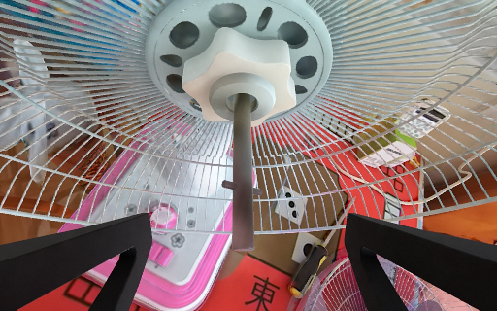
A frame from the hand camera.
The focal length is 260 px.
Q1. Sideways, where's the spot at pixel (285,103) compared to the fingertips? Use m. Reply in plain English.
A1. To line the gripper up with the spot at pixel (285,103), it needs to move 0.019 meters right.

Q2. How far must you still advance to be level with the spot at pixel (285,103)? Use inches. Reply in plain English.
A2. Along the tool axis, the spot at pixel (285,103) sits beyond the tool tip by 1.7 inches.

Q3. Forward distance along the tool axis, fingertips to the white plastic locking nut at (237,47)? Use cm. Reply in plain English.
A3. The forward offset of the white plastic locking nut at (237,47) from the gripper's fingertips along the gripper's pointing direction is 2.3 centimeters.

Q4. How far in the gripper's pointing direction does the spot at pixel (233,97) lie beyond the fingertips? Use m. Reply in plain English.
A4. The fingertips would draw level with the spot at pixel (233,97) after a forward move of 0.039 meters.

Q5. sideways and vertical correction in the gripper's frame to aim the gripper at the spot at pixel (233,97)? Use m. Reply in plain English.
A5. The alignment correction needed for the spot at pixel (233,97) in the end effector's frame is 0.007 meters left and 0.049 meters up.

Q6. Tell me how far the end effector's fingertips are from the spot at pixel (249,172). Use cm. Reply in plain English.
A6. Measured at the fingertips, my distance to the spot at pixel (249,172) is 2.2 centimeters.

